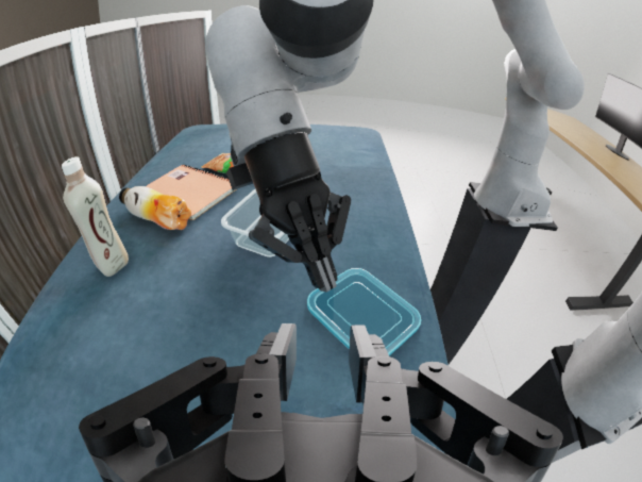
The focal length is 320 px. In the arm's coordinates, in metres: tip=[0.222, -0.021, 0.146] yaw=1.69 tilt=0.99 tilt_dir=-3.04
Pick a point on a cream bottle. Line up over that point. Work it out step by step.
Cream bottle: at (80, 200)
Where the gripper would land: (314, 449)
Error right in the picture ≈ -0.362 m
Error up in the picture ≈ 0.237 m
Picture right, in the arm's axes = (cos(yaw), sin(yaw)) = (cos(1.69), sin(1.69)) = (-0.119, 0.993)
Picture up, in the arm's axes = (-sin(yaw), cos(yaw)) = (-0.993, -0.119)
Move = error right × picture right + error up × picture up = -0.362 × (-0.119, 0.993) + 0.237 × (-0.993, -0.119) = (-0.192, -0.388) m
Goal = tip + move = (0.222, -0.021) + (-0.192, -0.388) = (0.030, -0.409) m
Length of the move = √((-0.192)² + (-0.388)²) = 0.433 m
Already lined up (within 0.02 m)? 0.433 ≥ 0.02, so no
